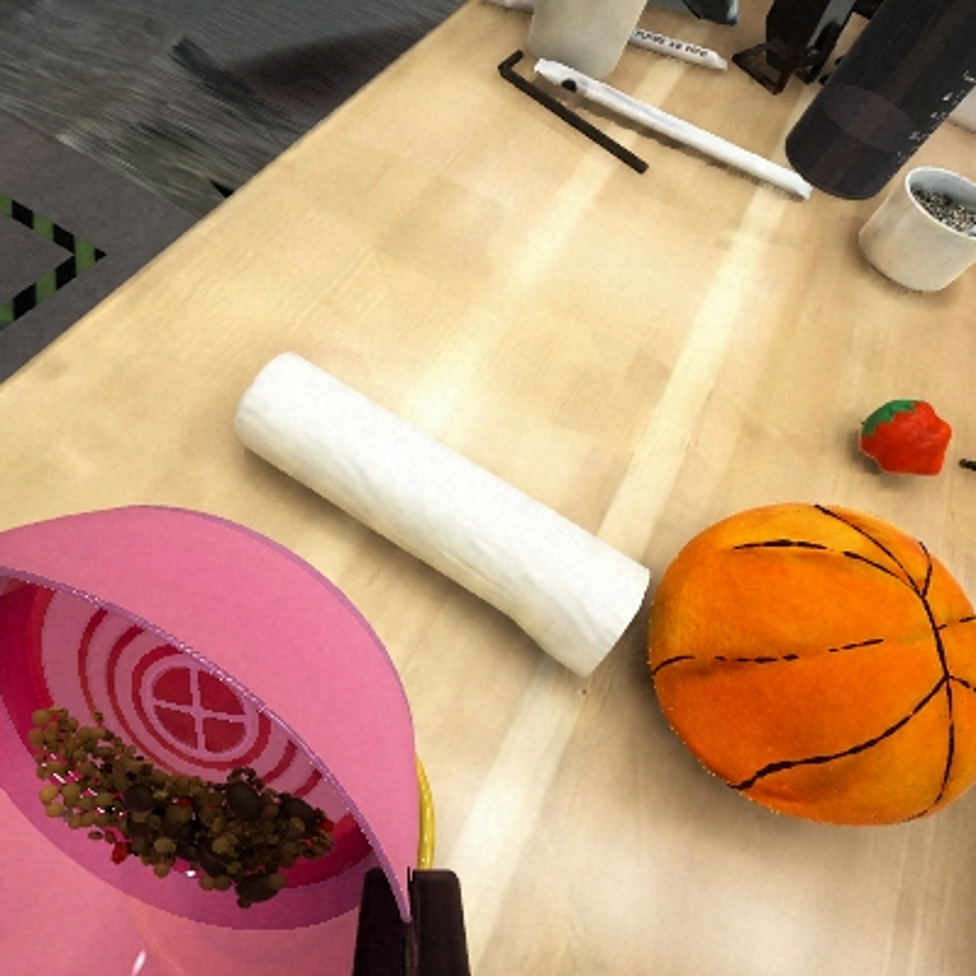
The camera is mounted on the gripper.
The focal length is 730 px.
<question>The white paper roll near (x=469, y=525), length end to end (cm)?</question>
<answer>20.2 cm.</answer>
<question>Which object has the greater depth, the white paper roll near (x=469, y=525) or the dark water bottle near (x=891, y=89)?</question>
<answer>The dark water bottle.</answer>
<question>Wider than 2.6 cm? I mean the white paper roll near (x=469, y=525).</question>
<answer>Yes.</answer>
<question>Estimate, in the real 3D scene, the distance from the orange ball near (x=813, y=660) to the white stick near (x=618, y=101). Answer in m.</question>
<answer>0.497 m.</answer>
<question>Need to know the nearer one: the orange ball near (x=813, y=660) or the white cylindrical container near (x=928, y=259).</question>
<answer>The orange ball.</answer>
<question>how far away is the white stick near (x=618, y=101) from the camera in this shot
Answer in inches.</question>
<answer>23.3 in.</answer>
